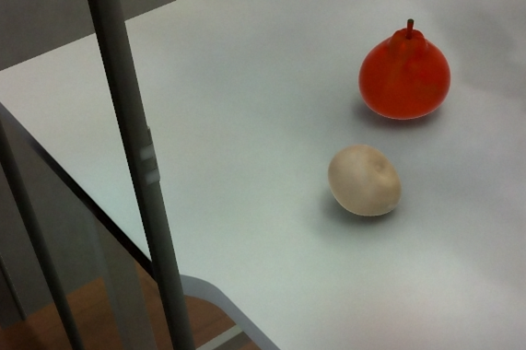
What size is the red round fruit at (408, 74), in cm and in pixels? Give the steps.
Actual size ≈ 8.3 cm
Opposite edges: (369, 107), (440, 49)
Size in the image = √((440 − 369)² + (107 − 49)²) = 92 px
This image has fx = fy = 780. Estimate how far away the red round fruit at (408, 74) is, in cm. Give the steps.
Depth = focal length × actual size ÷ size in the image = 780 × 8.3 ÷ 92 = 70.4 cm
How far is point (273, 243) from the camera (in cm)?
64.8
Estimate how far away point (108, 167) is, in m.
0.749
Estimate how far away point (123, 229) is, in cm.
67.9
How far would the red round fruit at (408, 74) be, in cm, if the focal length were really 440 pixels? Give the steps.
Depth = focal length × actual size ÷ size in the image = 440 × 8.3 ÷ 92 = 39.7 cm
